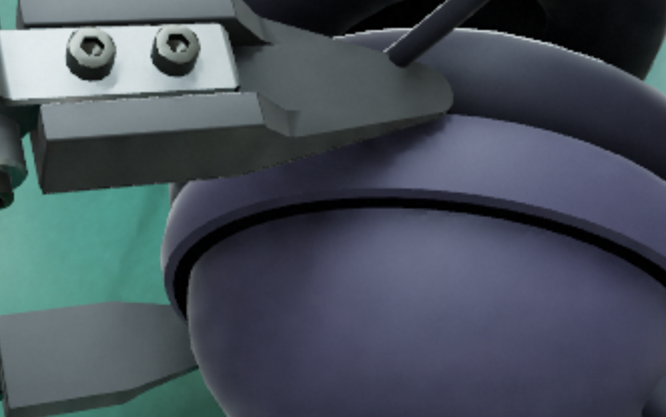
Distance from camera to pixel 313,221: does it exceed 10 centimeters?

Yes

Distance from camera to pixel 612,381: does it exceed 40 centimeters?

No

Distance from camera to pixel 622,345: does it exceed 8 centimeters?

Yes

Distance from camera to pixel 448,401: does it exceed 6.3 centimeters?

Yes

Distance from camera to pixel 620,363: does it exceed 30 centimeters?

No

